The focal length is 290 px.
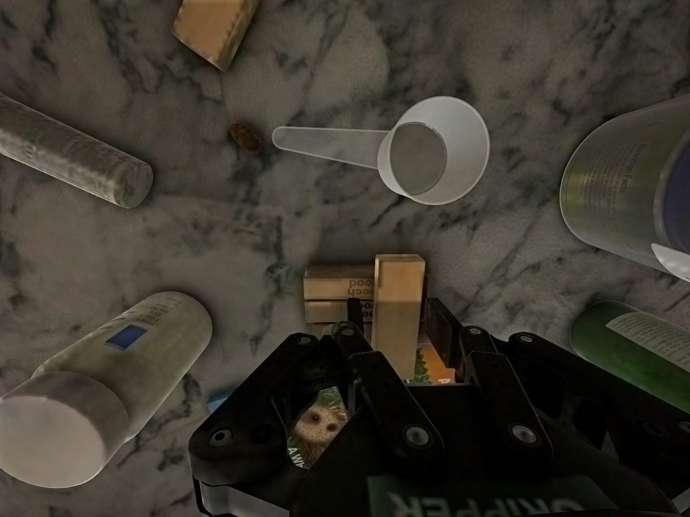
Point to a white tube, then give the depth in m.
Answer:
[77, 158], 0.146 m

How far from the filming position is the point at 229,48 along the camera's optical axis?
15.1 cm

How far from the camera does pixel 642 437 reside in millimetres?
72

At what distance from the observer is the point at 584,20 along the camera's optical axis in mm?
160

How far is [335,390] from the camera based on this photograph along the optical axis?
21.1 cm

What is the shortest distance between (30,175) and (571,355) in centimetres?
29.7

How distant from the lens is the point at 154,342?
0.15 meters

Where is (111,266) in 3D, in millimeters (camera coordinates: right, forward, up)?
(-156, 191, -5)

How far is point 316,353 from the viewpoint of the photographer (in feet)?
0.37

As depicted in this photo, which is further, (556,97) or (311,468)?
(556,97)

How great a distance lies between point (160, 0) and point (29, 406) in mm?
199

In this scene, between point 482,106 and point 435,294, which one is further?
point 435,294

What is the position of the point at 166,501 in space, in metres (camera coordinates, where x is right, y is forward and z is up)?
(-0.155, 0.248, -0.211)

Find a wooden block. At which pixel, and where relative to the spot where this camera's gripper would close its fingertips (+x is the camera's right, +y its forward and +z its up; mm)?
(324,279), offset (-40, 1, 19)

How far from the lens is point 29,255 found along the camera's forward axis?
0.615 ft

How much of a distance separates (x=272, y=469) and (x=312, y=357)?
0.04m

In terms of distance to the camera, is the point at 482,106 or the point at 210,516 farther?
the point at 482,106

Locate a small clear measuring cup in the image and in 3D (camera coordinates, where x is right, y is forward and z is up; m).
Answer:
(441,156), at (0.059, 0.175, 0.063)

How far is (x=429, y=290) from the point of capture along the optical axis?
0.20 m
